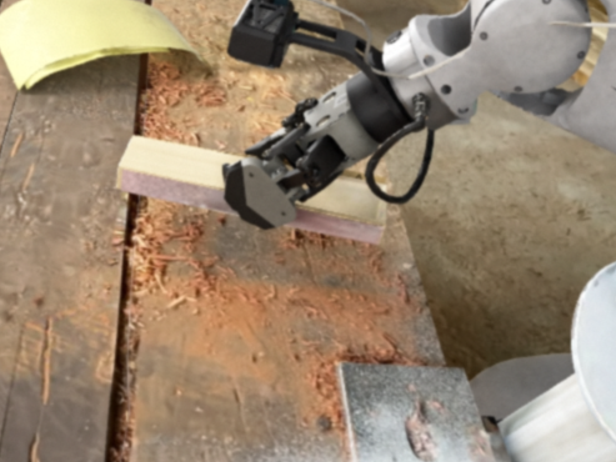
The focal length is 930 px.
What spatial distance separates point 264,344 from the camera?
0.684m

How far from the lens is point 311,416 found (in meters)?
0.637

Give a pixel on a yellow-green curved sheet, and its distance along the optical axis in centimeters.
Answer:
(31, 25), 95.7 centimeters

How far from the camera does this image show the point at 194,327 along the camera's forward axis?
0.685 metres

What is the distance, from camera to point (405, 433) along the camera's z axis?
63.2 centimetres

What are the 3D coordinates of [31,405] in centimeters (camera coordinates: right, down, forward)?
(-17.9, 11.3, 59.5)

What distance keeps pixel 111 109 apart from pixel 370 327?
14.19 inches

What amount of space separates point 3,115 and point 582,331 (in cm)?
59.1

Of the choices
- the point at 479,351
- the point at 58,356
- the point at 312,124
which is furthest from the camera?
the point at 479,351

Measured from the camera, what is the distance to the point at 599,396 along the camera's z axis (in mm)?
494

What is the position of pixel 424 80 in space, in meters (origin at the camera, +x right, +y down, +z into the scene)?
(0.079, -0.103, 0.640)

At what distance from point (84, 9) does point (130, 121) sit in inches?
7.10

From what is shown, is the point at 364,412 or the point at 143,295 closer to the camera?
the point at 364,412

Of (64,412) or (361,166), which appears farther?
(361,166)

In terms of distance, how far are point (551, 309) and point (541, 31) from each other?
4.821ft

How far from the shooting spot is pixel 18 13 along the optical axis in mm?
983

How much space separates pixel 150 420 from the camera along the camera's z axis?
0.609 metres

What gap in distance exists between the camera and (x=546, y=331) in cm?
192.9
